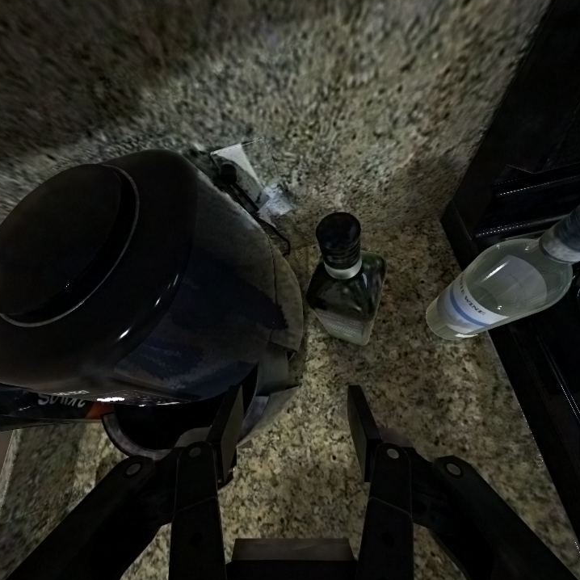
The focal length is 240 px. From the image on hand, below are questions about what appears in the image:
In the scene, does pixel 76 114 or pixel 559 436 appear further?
pixel 559 436

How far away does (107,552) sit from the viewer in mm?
80

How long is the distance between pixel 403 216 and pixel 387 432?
44.6cm

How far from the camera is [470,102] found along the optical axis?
0.262 m

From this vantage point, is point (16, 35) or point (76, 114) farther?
point (76, 114)

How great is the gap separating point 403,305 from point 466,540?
37.8 centimetres

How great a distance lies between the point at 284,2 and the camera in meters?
0.181

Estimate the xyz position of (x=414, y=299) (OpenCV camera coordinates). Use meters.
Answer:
(0.228, 0.016, 0.420)

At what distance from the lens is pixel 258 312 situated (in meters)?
0.263

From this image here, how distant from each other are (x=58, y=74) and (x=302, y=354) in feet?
1.473

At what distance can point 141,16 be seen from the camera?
0.183 meters

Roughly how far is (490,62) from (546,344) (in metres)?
0.348

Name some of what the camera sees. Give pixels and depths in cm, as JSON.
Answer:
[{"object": "air fryer", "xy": [98, 250], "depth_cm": 16.9}, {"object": "dark bottle", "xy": [342, 291], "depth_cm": 21.3}, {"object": "clear bottle", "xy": [484, 303], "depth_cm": 22.9}]

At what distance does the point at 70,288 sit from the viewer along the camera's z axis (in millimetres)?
174

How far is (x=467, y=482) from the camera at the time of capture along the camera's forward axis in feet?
0.245

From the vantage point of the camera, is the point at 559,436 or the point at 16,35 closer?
the point at 16,35

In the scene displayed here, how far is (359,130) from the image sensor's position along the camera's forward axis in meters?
0.283

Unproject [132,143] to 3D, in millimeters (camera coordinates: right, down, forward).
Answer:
(-179, -169, 274)
